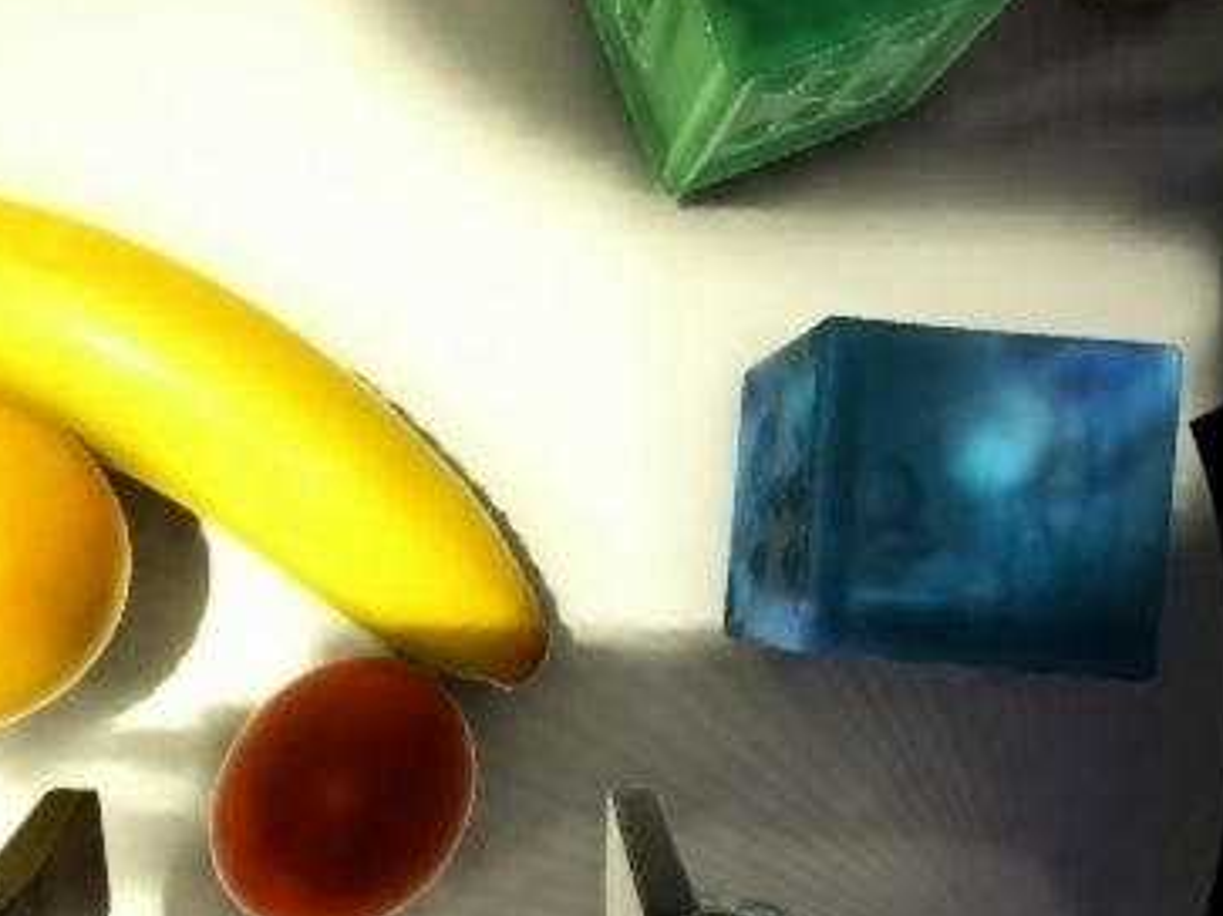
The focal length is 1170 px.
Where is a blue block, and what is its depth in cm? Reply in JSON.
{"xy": [881, 436], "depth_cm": 18.1}
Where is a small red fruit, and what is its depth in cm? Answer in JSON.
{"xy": [355, 813], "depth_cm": 18.8}
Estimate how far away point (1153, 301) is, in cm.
23.6
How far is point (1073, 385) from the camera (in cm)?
18.2
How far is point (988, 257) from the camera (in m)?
0.235
